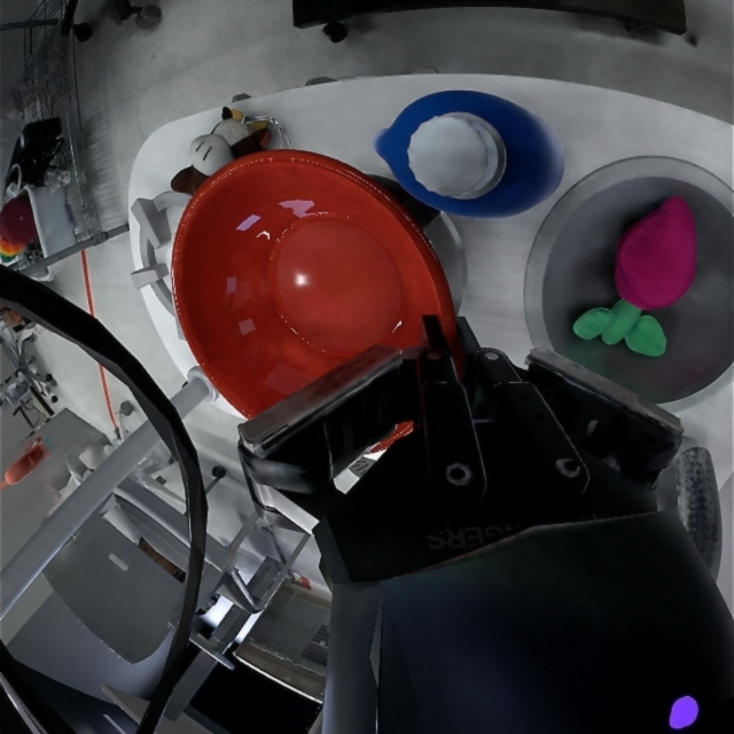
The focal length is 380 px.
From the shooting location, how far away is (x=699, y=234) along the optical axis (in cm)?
17.0

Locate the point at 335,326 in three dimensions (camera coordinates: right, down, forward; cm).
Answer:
(-1.9, -2.5, 22.9)

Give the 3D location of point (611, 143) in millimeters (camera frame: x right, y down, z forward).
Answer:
(125, -114, 143)

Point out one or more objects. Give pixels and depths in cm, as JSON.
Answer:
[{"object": "small plush cow", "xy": [225, 149], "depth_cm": 20.0}, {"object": "beetroot plushy", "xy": [641, 256], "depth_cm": 18.1}]

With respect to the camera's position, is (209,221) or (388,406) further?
(209,221)

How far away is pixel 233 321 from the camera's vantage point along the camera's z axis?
0.228m

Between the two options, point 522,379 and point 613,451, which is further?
point 522,379

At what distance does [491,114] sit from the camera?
0.281ft

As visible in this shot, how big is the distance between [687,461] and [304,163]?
0.647ft

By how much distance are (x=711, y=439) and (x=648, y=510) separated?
8.70 inches

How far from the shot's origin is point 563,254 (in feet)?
0.714

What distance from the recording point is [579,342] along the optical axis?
23.8 centimetres

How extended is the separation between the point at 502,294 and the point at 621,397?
0.129 meters

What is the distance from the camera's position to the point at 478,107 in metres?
0.086

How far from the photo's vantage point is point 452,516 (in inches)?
2.83

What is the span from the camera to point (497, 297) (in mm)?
217

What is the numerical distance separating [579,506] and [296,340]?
20.0cm

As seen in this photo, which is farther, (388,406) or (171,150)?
(171,150)
